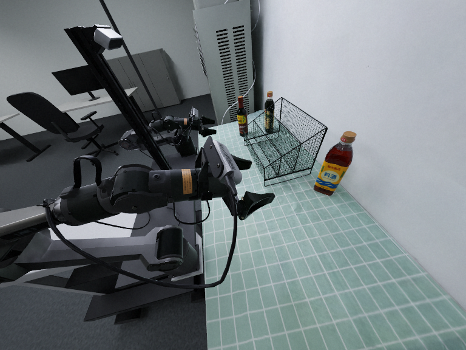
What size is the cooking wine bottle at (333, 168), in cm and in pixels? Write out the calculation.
Actual size ≈ 25.3 cm
Edges: (321, 193), (352, 131)
Size in the image = √((352 − 321)² + (193 − 131)²) = 69 px
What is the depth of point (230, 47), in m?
0.939
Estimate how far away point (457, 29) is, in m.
0.254
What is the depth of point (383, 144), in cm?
41.4
